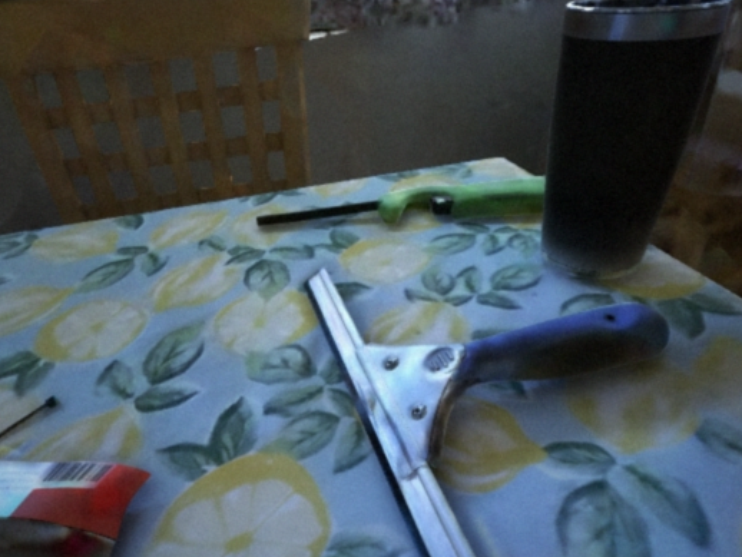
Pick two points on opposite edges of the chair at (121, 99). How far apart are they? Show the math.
Actual size ~ 37.6 cm
Endpoints: (17, 113), (303, 76)
Size in the image = sqrt((303 - 17)**2 + (113 - 76)**2) = 288 px
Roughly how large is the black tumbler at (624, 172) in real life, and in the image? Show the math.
Actual size ~ 16.5 cm
Endpoints: (609, 279), (647, 14)
Size in the image = sqrt((647 - 609)**2 + (279 - 14)**2) = 268 px
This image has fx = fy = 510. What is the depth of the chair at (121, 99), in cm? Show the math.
Distance from the camera = focal length * actual size / size in the image = 510 * 37.6 / 288 = 66.6 cm
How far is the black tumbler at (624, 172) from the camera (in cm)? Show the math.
Distance from the camera = focal length * actual size / size in the image = 510 * 16.5 / 268 = 31.4 cm
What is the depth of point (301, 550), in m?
0.215
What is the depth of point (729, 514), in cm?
21.5
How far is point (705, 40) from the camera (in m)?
0.278
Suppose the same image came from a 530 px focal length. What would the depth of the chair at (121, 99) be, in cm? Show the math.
Distance from the camera = focal length * actual size / size in the image = 530 * 37.6 / 288 = 69.2 cm
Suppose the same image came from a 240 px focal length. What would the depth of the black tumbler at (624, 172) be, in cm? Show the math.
Distance from the camera = focal length * actual size / size in the image = 240 * 16.5 / 268 = 14.8 cm
